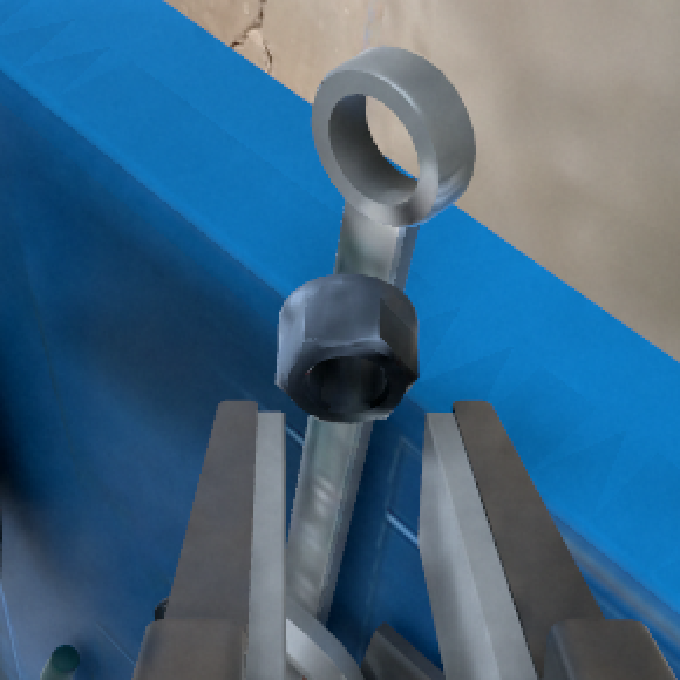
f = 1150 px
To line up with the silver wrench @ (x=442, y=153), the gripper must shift right.
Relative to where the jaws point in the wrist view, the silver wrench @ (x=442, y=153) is 0.032m up.
